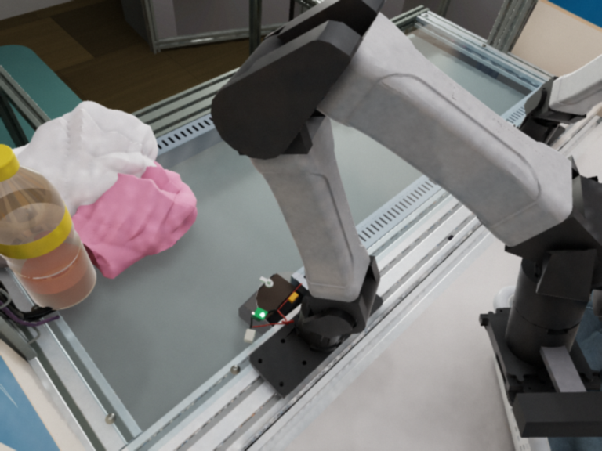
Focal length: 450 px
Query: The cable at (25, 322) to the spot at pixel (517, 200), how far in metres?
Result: Roughly 0.544m.
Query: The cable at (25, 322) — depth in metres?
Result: Somewhere near 0.536m.
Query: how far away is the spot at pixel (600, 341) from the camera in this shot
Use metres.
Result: Depth: 0.536m.
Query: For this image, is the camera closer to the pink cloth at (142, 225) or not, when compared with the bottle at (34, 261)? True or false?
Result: False
